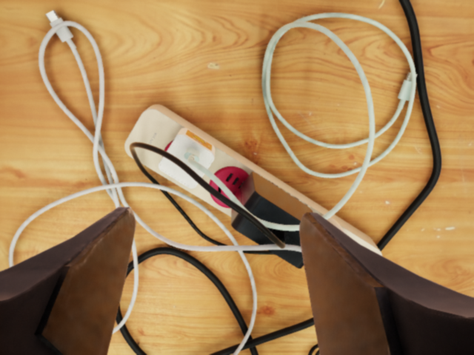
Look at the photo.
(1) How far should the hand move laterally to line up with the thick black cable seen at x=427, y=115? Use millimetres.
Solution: 173 millimetres right.
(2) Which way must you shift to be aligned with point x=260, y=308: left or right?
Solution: Right.
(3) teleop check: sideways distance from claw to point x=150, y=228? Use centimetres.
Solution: 7.5 centimetres left.
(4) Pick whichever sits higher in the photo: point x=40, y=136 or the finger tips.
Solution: Point x=40, y=136.
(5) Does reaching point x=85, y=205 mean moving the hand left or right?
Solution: Left.
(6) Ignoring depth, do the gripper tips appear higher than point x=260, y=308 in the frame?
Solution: Yes.
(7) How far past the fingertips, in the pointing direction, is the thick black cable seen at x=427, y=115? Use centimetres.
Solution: 16.5 centimetres.
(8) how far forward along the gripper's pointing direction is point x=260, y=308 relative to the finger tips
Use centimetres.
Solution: 5.6 centimetres.
